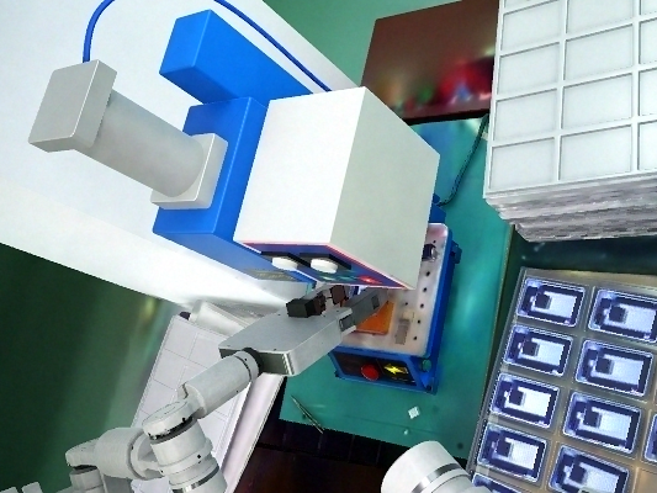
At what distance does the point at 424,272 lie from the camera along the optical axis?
1.209 meters

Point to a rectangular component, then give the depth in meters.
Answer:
[504,441], 1.075 meters

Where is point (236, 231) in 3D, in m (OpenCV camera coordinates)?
(-0.120, -0.020, 0.898)

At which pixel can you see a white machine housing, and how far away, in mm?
(351, 175), 828 mm

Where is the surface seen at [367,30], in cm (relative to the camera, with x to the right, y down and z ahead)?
(15.8, -86.7, 277.0)

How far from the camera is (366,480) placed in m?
2.003

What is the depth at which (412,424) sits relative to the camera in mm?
1245

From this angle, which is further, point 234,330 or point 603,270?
point 234,330

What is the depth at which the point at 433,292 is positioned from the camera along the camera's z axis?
3.889 ft

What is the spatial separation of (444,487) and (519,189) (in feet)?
1.864

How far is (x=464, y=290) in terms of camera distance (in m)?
1.273

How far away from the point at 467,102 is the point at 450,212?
0.288 m

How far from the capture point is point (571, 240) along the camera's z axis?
1.141 metres

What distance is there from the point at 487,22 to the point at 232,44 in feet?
2.625

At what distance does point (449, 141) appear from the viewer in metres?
1.408

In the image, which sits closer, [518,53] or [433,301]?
[518,53]

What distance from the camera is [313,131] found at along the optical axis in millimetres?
874

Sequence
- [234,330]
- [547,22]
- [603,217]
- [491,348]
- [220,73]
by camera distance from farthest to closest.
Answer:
1. [234,330]
2. [491,348]
3. [547,22]
4. [603,217]
5. [220,73]

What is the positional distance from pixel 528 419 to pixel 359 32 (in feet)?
6.813
